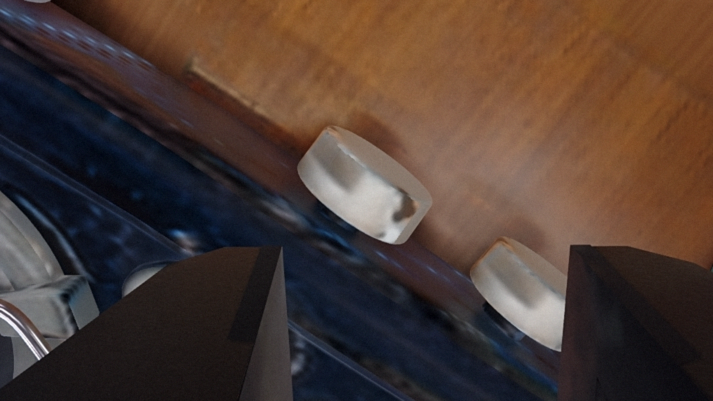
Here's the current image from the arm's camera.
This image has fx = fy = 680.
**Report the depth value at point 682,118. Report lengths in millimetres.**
Approximately 173 millimetres

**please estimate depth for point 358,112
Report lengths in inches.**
Approximately 6.7 inches

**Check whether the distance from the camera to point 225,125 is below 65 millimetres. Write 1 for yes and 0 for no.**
0

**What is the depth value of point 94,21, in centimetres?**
Approximately 16.4 centimetres

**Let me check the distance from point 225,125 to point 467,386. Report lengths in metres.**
Approximately 0.080 metres

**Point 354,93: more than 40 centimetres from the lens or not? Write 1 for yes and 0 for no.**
0

